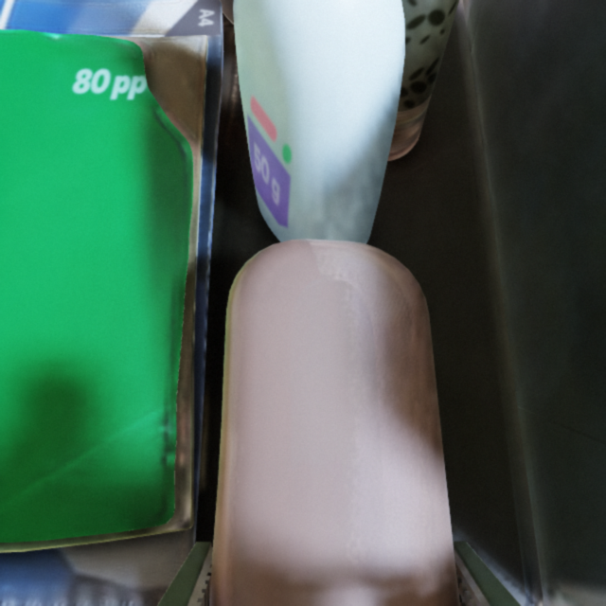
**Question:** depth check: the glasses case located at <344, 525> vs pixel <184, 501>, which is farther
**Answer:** Pixel <184, 501>.

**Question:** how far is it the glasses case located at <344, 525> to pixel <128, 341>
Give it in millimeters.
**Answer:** About 121 millimeters.

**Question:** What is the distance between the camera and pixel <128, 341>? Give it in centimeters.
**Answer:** About 21.2 centimeters.

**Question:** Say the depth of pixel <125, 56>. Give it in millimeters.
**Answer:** About 275 millimeters.

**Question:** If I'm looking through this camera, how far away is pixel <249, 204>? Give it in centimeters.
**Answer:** About 29.4 centimeters.

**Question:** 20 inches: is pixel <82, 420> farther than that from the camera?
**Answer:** No.

